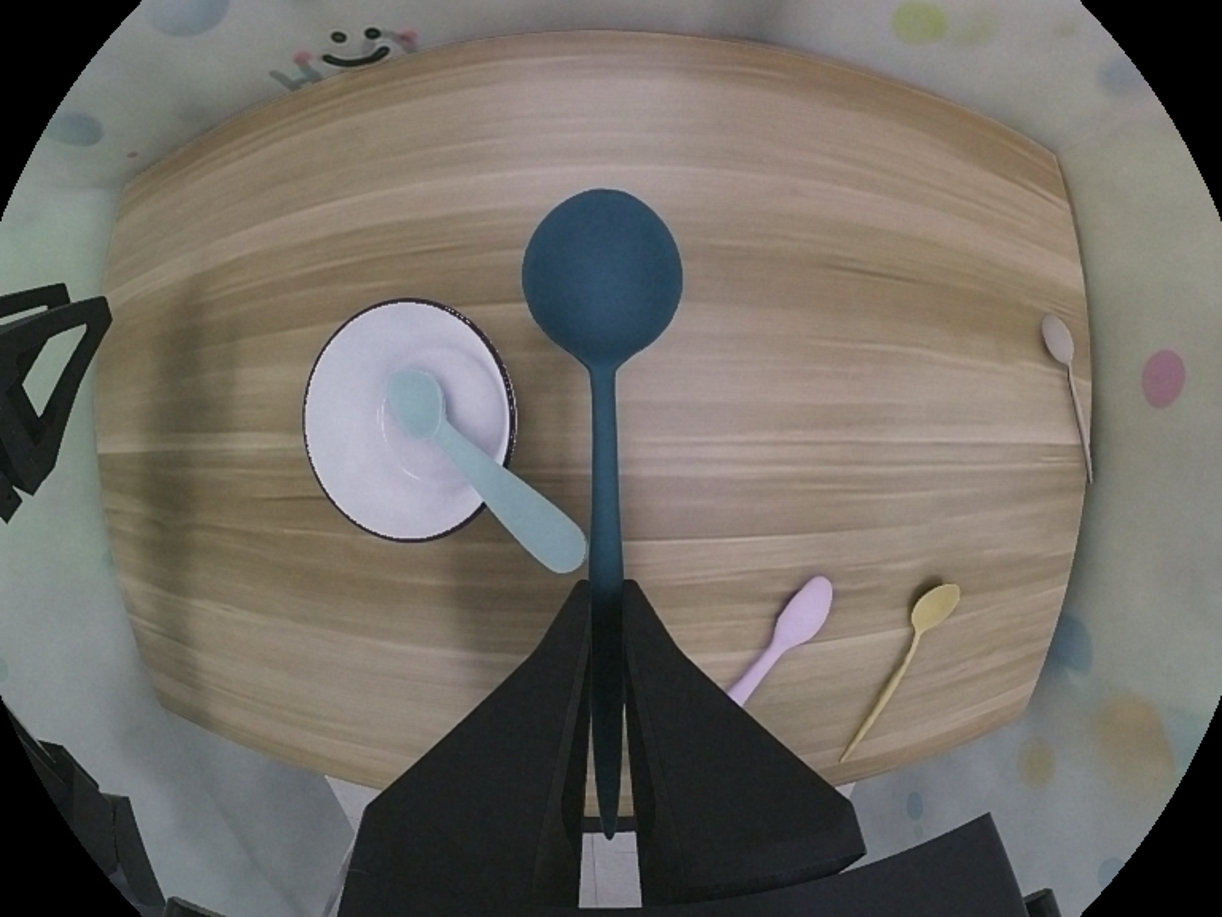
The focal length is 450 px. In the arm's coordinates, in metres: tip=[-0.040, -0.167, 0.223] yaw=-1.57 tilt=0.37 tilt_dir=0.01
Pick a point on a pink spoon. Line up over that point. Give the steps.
Pink spoon: at (804, 604)
Where the gripper would land: (607, 487)
Gap right in the picture ≈ 0.121 m
Gap up in the picture ≈ -0.075 m
Picture right, in the arm's axes = (cos(yaw), sin(yaw)) = (cos(-1.57), sin(-1.57)) = (0.001, -1.000)
Picture up, in the arm's axes = (-sin(yaw), cos(yaw)) = (1.000, 0.001)
Move = gap right · picture right + gap up · picture up = 0.121 · (0.001, -1.000) + (-0.075) · (1.000, 0.001) = (-0.075, -0.121) m
New position = tip + move = (-0.040, -0.167) + (-0.075, -0.121) = (-0.115, -0.288) m
Distance to move = √((-0.075)² + (-0.121)²) = 0.142 m
Lined up already (within 0.02 m)? 0.142 ≥ 0.02, so no
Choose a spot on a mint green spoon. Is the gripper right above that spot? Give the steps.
Mint green spoon: at (505, 497)
Where the gripper would land: (607, 487)
Gap right in the picture ≈ -0.042 m
Gap up in the picture ≈ 0.010 m (measured in the arm's xy plane; from this camera angle, the point appears below the landing spot)
Picture right, in the arm's axes = (cos(yaw), sin(yaw)) = (cos(-1.57), sin(-1.57)) = (0.001, -1.000)
Picture up, in the arm's axes = (-sin(yaw), cos(yaw)) = (1.000, 0.001)
Move = gap right · picture right + gap up · picture up = -0.042 · (0.001, -1.000) + 0.010 · (1.000, 0.001) = (0.010, 0.042) m
New position = tip + move = (-0.040, -0.167) + (0.010, 0.042) = (-0.030, -0.125) m
Distance to move = √(0.010² + 0.042²) = 0.043 m
Lined up (within 0.02 m)? 0.043 ≥ 0.02, so no
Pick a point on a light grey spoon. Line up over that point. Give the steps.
Light grey spoon: at (1060, 352)
Where the gripper would land: (607, 487)
Gap right in the picture ≈ 0.371 m
Gap up in the picture ≈ 0.101 m
Picture right, in the arm's axes = (cos(yaw), sin(yaw)) = (cos(-1.57), sin(-1.57)) = (0.001, -1.000)
Picture up, in the arm's axes = (-sin(yaw), cos(yaw)) = (1.000, 0.001)
Move = gap right · picture right + gap up · picture up = 0.371 · (0.001, -1.000) + 0.101 · (1.000, 0.001) = (0.101, -0.371) m
New position = tip + move = (-0.040, -0.167) + (0.101, -0.371) = (0.061, -0.538) m
Distance to move = √(0.101² + (-0.371)²) = 0.385 m
Lined up already (within 0.02 m)? 0.385 ≥ 0.02, so no
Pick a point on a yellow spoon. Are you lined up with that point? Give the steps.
Yellow spoon: at (944, 599)
Where the gripper would land: (607, 487)
Gap right in the picture ≈ 0.247 m
Gap up in the picture ≈ -0.090 m
Picture right, in the arm's axes = (cos(yaw), sin(yaw)) = (cos(-1.57), sin(-1.57)) = (0.001, -1.000)
Picture up, in the arm's axes = (-sin(yaw), cos(yaw)) = (1.000, 0.001)
Move = gap right · picture right + gap up · picture up = 0.247 · (0.001, -1.000) + (-0.090) · (1.000, 0.001) = (-0.090, -0.247) m
New position = tip + move = (-0.040, -0.167) + (-0.090, -0.247) = (-0.130, -0.414) m
Distance to move = √((-0.090)² + (-0.247)²) = 0.263 m
Lined up (within 0.02 m)? 0.263 ≥ 0.02, so no
